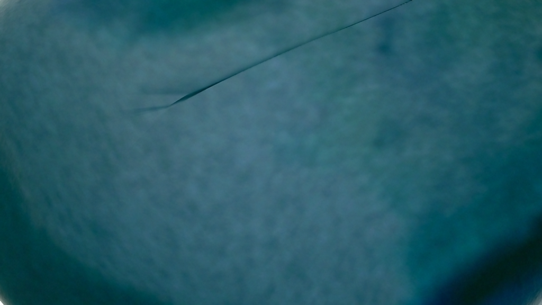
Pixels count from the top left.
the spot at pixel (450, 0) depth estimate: 6.1 centimeters
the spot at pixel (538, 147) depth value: 5.6 centimeters
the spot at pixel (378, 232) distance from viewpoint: 5.2 centimeters
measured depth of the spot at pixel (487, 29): 6.0 centimeters
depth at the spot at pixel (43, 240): 5.4 centimeters
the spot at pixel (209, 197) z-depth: 4.9 centimeters
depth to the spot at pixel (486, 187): 5.5 centimeters
